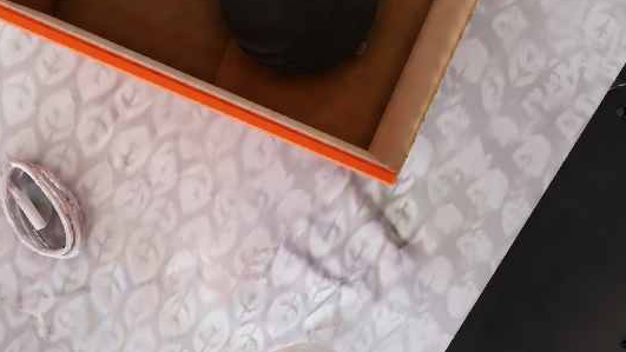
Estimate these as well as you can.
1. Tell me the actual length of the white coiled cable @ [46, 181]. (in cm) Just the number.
6.0
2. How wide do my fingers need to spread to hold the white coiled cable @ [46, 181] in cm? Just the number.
3.6
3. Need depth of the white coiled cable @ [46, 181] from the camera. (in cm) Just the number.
28.6
